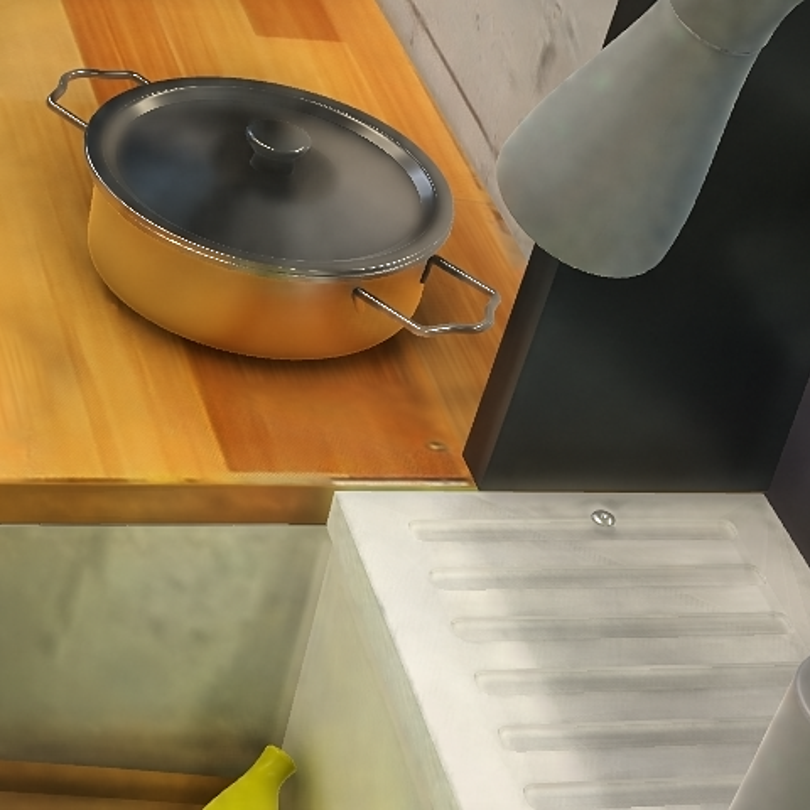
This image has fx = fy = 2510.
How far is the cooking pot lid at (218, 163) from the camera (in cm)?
65.2
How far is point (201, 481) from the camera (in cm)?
59.5
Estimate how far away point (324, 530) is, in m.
0.613
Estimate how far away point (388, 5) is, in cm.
82.6
